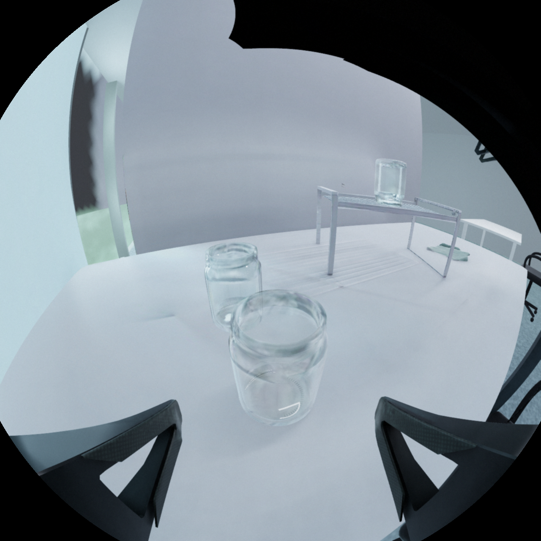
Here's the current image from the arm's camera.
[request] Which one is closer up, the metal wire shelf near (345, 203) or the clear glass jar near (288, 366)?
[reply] the clear glass jar
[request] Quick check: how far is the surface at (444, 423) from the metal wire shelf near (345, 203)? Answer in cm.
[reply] ~39.8 cm
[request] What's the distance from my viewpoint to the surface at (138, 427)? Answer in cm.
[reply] ~4.7 cm
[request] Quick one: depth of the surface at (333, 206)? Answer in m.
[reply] ~0.387 m
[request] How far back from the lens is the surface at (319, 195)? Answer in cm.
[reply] ~58.1 cm
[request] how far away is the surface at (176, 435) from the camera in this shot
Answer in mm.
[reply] ~68 mm
